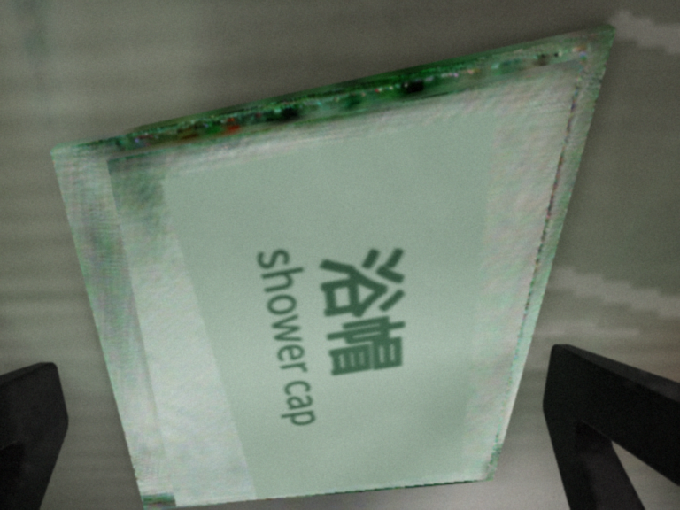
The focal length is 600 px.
Which object has the greater depth, the spot at pixel column 581, row 102 or the spot at pixel column 235, row 433? The spot at pixel column 235, row 433, by depth.
What's the depth of the spot at pixel column 499, row 312 in this frame? No need to be exact. That's 0.11 m.
what is distance of the spot at pixel column 405, row 129 to the camera
No need to be exact. 0.09 m or so.
Determine whether the spot at pixel column 127, row 183 is positioned at a distance of less than 0.051 m from the camera. Reply YES or NO. NO
Depth of the spot at pixel column 183, row 235 from the viewer? No need to be exact. 0.10 m or so.
Tell me if the spot at pixel column 610, row 476 is beyond 0.048 m from the camera. Reply YES or NO. YES
